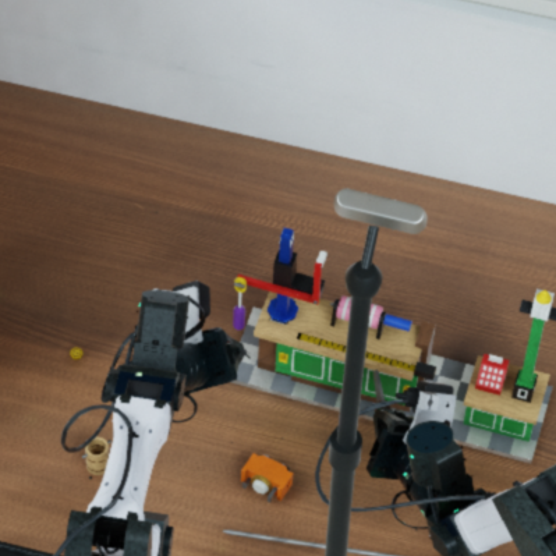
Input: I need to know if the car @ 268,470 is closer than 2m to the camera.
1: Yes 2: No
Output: 2
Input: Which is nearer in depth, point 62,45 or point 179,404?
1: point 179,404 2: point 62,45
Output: 1
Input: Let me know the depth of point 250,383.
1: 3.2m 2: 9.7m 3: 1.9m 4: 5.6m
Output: 1
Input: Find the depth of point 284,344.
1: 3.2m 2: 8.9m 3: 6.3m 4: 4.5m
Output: 1
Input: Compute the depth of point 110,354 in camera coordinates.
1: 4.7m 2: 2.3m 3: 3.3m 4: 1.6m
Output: 3
